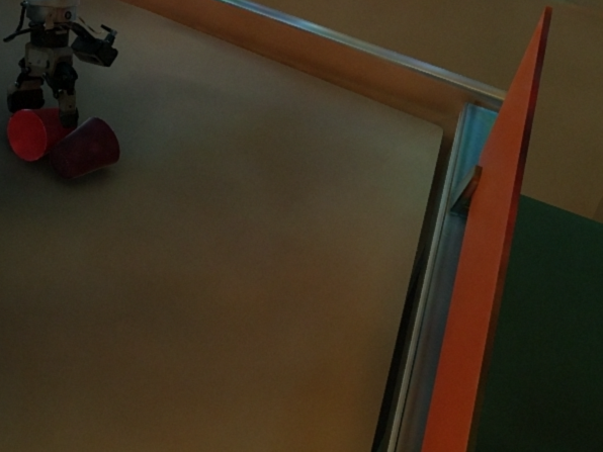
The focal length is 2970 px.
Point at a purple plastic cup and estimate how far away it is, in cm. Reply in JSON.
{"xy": [83, 147], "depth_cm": 438.3}
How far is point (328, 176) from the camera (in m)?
4.591
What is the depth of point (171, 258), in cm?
433.5
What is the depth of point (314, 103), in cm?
472.8
